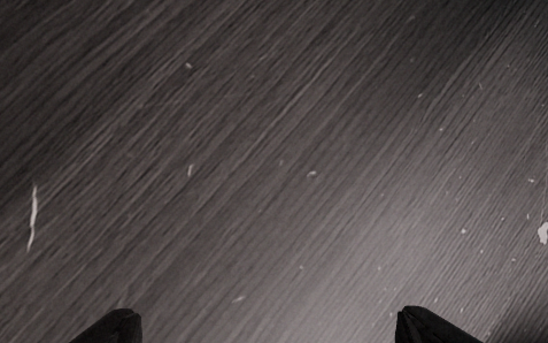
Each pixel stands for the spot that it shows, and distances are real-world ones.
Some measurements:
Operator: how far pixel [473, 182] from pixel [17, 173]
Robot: Approx. 20.6 centimeters
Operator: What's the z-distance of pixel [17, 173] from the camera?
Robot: Approx. 16.9 centimeters
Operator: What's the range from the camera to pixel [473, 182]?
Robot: Approx. 24.0 centimeters
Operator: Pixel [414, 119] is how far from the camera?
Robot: Approx. 23.0 centimeters
